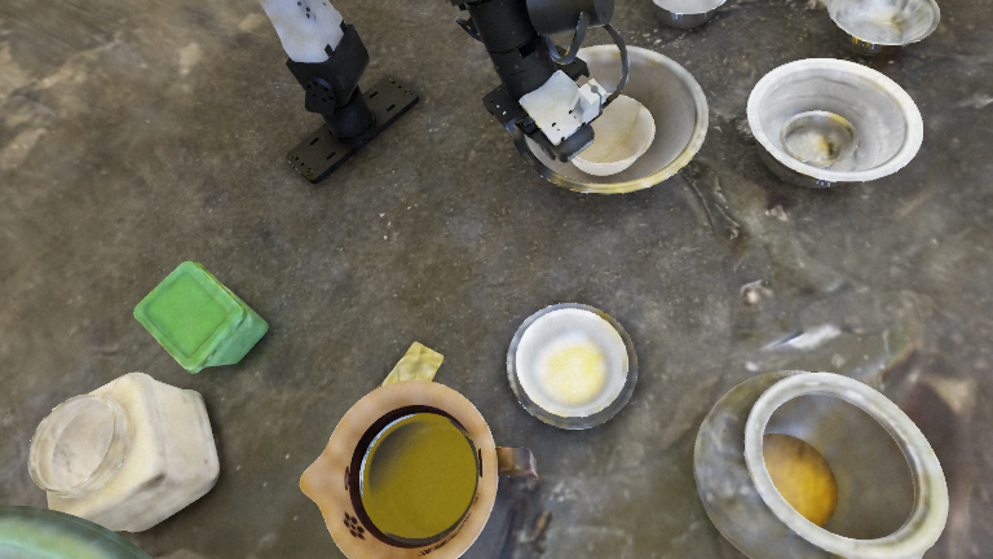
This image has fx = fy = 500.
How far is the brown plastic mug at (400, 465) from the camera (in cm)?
39.8
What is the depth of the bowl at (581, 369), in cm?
48.7
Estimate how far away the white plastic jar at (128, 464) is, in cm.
50.3
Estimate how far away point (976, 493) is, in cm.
44.0
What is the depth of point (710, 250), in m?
0.568
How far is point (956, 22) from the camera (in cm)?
66.1
